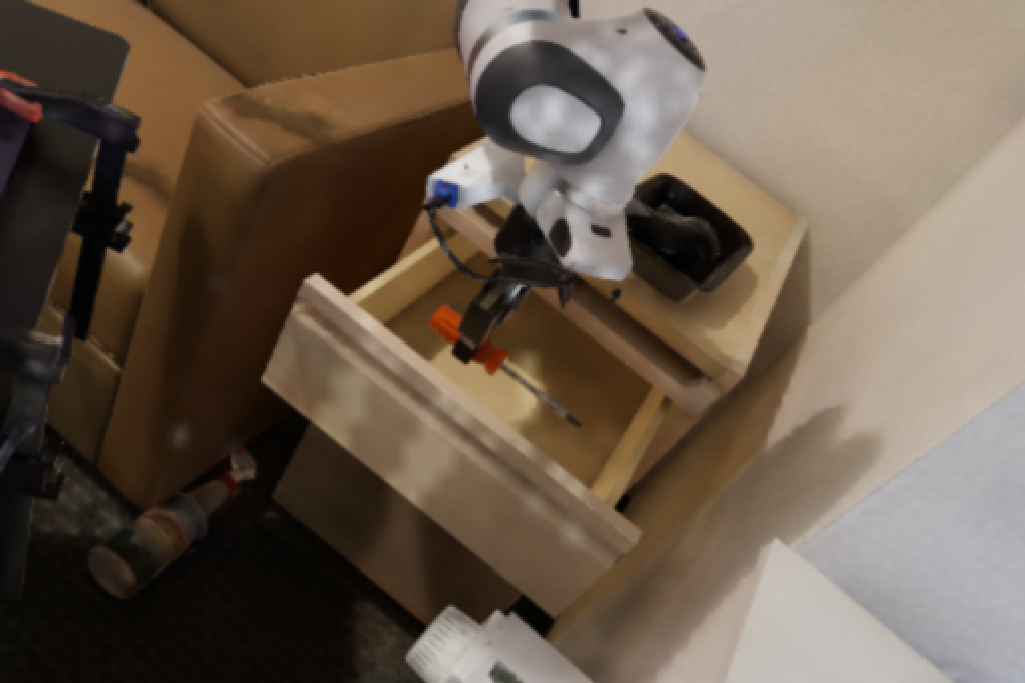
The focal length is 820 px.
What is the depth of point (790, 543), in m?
0.659
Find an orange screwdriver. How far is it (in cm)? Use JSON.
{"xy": [491, 364], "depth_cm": 83.4}
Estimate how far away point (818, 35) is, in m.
1.154
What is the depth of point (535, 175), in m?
0.700
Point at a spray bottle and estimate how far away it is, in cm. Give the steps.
Position in the image: (171, 519)
Endpoints: (98, 584), (251, 457)
Size in the image = √((251 - 98)² + (584 - 457)²) = 199 px
Physical size ≈ 30.7 cm
Depth = focal length · physical size / size in the image = 820 · 30.7 / 199 = 126.5 cm
